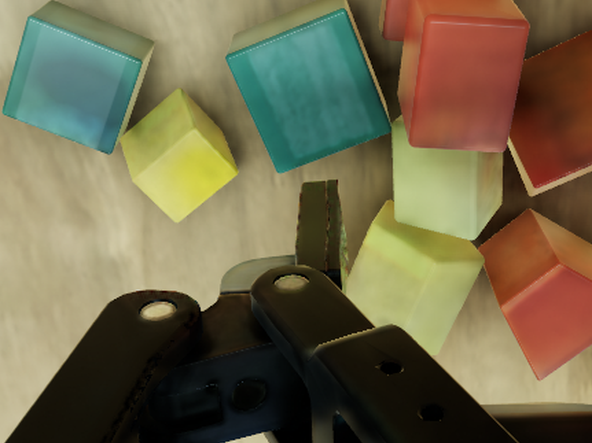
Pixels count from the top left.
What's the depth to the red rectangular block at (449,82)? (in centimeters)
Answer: Relative to the camera, the red rectangular block at (449,82) sits at a depth of 22.2 cm.
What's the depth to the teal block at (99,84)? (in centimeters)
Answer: Relative to the camera, the teal block at (99,84) sits at a depth of 25.4 cm.
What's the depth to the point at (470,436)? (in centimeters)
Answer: Relative to the camera, the point at (470,436) sits at a depth of 8.4 cm.
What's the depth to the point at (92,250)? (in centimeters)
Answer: Relative to the camera, the point at (92,250) sits at a depth of 30.6 cm.
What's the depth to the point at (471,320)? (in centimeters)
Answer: Relative to the camera, the point at (471,320) sits at a depth of 31.8 cm.
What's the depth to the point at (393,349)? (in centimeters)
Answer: Relative to the camera, the point at (393,349) sits at a depth of 9.8 cm.
